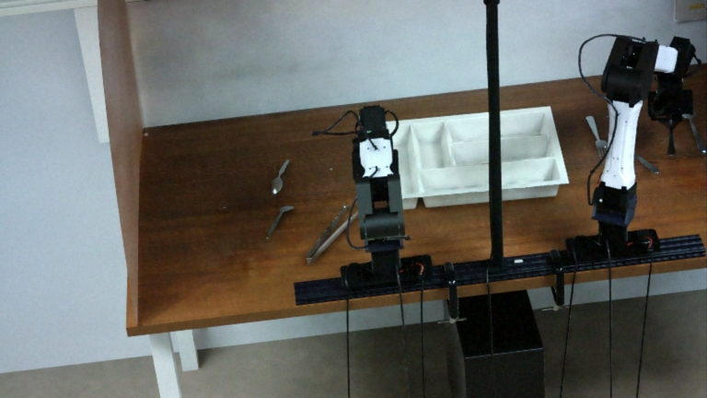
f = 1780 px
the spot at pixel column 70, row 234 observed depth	467 cm
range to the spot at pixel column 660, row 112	403 cm
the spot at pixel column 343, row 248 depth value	401 cm
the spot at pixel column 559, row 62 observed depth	450 cm
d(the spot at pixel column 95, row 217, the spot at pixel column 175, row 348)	49 cm
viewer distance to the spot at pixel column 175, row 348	492 cm
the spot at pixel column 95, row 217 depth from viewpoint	465 cm
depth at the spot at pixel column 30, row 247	468 cm
